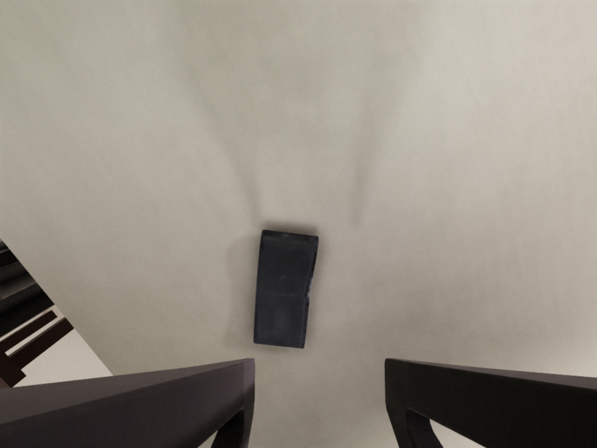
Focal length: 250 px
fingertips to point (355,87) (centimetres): 10
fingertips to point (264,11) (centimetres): 13
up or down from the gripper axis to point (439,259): up
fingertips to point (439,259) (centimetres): 8
